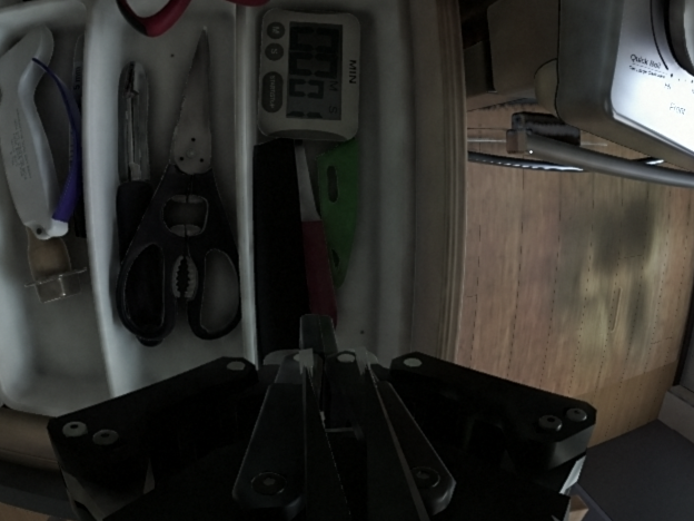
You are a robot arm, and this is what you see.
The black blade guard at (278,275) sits 10.3 inches from the camera.
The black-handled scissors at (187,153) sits 9.6 inches from the camera.
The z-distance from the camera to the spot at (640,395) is 55.6 inches.
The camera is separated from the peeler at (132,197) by 9.4 inches.
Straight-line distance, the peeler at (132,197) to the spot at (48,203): 2.1 inches.
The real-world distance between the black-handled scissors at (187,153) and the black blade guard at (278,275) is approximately 3.7 inches.
